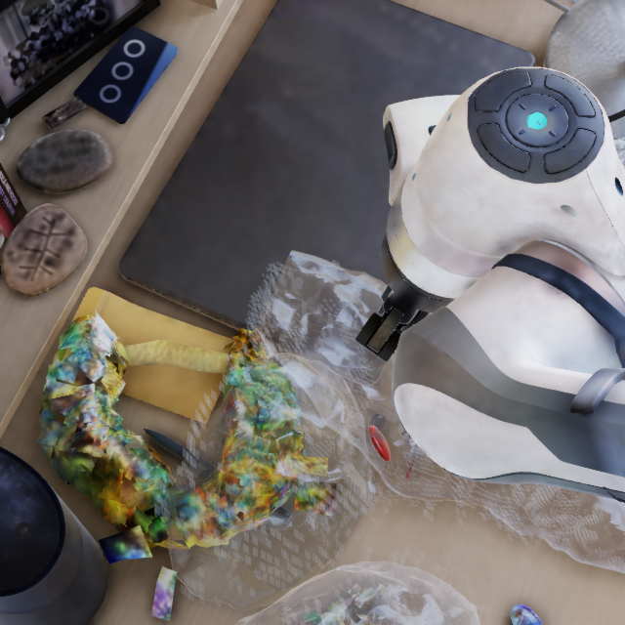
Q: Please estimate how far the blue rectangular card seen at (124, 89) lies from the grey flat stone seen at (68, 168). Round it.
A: about 10cm
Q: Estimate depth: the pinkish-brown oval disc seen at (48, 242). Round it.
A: about 114cm
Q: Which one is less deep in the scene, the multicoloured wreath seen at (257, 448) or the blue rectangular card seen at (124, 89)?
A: the multicoloured wreath
